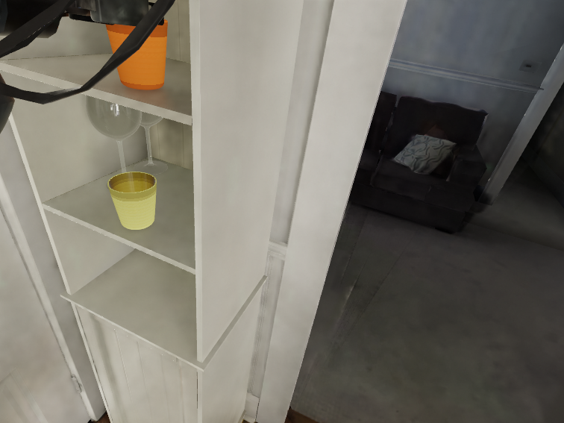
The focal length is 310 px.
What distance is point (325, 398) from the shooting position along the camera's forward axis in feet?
4.72

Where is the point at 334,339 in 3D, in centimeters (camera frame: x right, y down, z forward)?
(28.6, 69.8, 170.5)

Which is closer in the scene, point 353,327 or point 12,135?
point 12,135

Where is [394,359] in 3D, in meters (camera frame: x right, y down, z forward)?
(0.593, 0.784, 1.654)

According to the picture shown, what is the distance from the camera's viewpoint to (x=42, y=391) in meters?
0.95

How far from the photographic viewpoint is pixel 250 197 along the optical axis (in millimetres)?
583

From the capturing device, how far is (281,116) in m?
0.60

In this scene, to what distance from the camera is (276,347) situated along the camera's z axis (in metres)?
1.02

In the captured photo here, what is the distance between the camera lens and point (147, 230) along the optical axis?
0.57 m

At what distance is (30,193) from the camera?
725mm

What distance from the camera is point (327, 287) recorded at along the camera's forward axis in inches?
79.77

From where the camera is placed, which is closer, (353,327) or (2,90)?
(2,90)

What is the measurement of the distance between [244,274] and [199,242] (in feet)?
0.83

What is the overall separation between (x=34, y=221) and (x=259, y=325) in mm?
682

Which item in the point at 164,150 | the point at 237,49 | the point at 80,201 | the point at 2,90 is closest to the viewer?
the point at 2,90

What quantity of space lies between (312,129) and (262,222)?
0.23m

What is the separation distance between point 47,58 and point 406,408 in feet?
5.83
